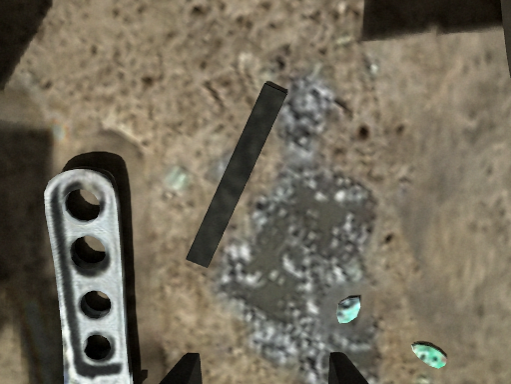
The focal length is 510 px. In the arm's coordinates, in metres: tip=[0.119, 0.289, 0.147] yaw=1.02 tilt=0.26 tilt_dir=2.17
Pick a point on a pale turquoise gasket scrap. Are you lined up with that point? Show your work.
Pale turquoise gasket scrap: pixel (349, 307)
Where the gripper would land: (240, 229)
Offset right in the picture ~ 0.051 m
Offset up in the picture ~ -0.039 m
Picture right, in the arm's axes = (cos(yaw), sin(yaw)) = (cos(1.02), sin(1.02)) = (0.523, 0.852)
Picture up, in the arm's axes = (-sin(yaw), cos(yaw)) = (-0.852, 0.523)
Move = offset right * picture right + offset up * picture up = 0.051 * (0.523, 0.852) + (-0.039) * (-0.852, 0.523) = (0.060, 0.023) m
Goal = tip + move = (0.119, 0.289) + (0.060, 0.023) = (0.179, 0.312) m
Distance to move = sqrt(0.060**2 + 0.023**2) = 0.064 m
Lined up (within 0.02 m)? 0.064 >= 0.02, so no
